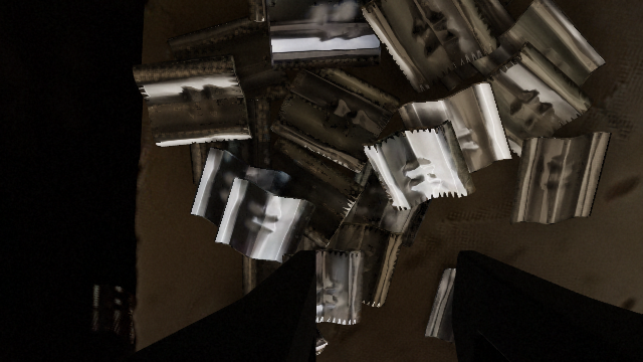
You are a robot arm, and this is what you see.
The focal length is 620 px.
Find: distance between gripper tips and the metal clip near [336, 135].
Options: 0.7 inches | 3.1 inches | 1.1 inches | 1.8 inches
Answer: 1.1 inches
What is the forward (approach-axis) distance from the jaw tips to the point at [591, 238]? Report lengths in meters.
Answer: 0.013 meters
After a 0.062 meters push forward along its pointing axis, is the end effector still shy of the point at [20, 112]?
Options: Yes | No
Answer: No
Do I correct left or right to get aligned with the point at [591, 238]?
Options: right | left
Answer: right
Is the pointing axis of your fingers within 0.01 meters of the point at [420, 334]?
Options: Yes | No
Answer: No
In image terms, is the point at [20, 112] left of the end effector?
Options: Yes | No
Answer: Yes
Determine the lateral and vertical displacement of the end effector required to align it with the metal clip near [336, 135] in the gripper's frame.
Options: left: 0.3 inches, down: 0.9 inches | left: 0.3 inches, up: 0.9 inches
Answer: left: 0.3 inches, up: 0.9 inches
